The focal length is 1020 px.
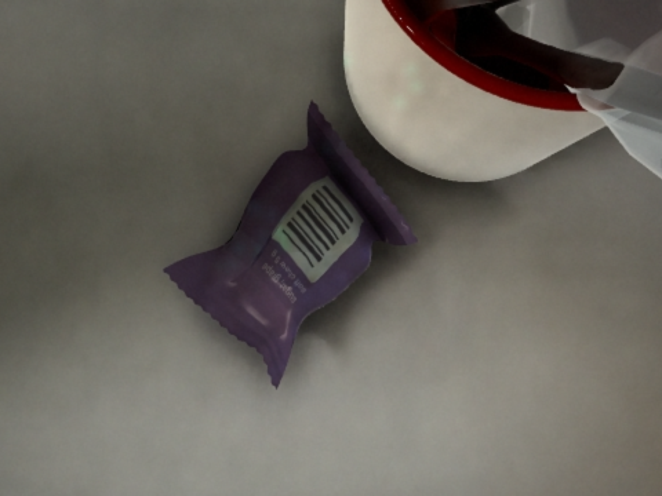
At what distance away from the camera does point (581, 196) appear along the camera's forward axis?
0.307 meters

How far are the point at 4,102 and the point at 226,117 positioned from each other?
2.53 inches

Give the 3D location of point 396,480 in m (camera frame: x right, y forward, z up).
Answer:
(0.019, 0.291, -0.066)

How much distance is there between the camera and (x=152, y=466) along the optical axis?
288 millimetres

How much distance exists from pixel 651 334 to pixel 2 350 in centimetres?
18.9

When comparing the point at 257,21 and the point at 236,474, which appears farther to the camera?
the point at 257,21

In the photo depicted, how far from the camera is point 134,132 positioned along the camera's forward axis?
30.1 centimetres

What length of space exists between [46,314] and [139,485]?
0.055 meters

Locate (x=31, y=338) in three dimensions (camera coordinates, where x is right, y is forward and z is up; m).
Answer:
(-0.085, 0.291, -0.026)

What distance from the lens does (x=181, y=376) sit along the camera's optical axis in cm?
29.2

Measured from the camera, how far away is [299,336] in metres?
0.296

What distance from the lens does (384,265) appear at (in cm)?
30.0

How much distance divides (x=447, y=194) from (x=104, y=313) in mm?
106

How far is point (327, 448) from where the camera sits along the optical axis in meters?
0.291

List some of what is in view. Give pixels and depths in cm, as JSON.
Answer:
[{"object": "purple wrapper", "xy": [298, 245], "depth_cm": 28.2}, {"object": "white mug", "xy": [470, 135], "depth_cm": 23.5}]

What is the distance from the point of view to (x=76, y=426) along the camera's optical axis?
0.288 metres
